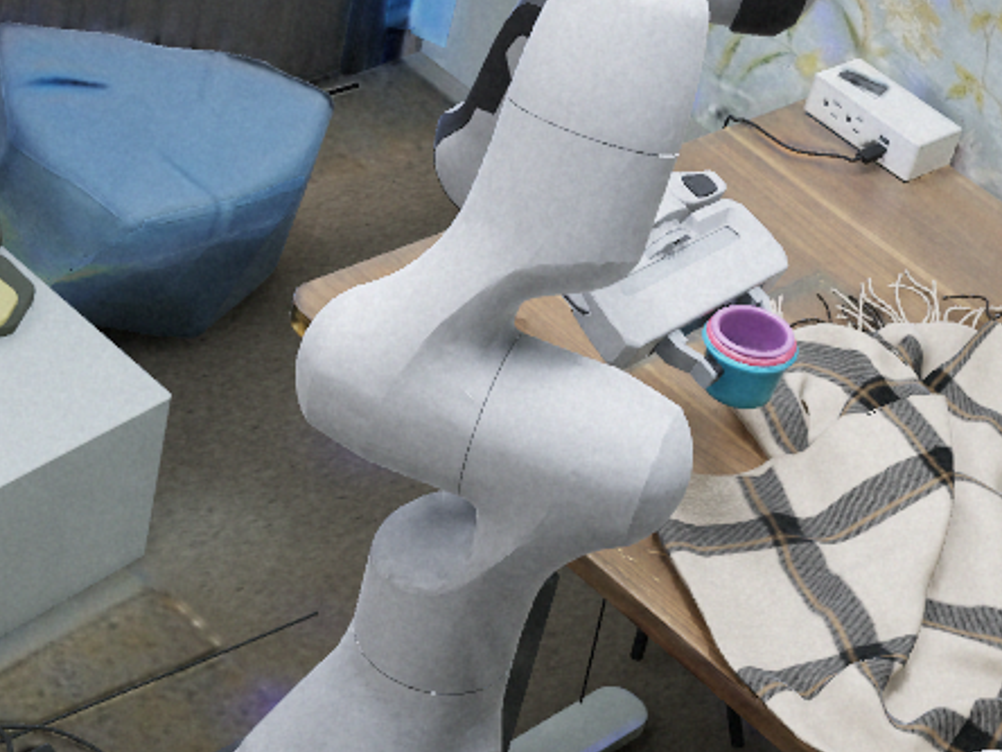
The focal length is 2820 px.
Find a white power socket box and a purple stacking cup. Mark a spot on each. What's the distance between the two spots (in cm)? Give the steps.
White power socket box: at (883, 105), depth ≈ 275.5 cm
Purple stacking cup: at (745, 326), depth ≈ 218.8 cm
Difference across the image ≈ 29.8 cm
Depth difference = 275.5 - 218.8 = 56.7 cm
Straight-line distance = √(difference across the image² + depth difference²) = √(29.8² + 56.7²) = 64.1 cm
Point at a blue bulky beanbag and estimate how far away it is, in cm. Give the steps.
Location: (141, 195)
Opposite edges: (114, 327), (167, 47)
Apparent size = √((167 - 114)² + (327 - 47)²) = 285 px
Actual size ≈ 37.0 cm
Distance from the camera = focal length × actual size / apparent size = 2820 × 37.0 / 285 = 366.1 cm
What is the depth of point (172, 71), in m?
3.541
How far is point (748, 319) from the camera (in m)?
2.185
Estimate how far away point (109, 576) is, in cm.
335.3
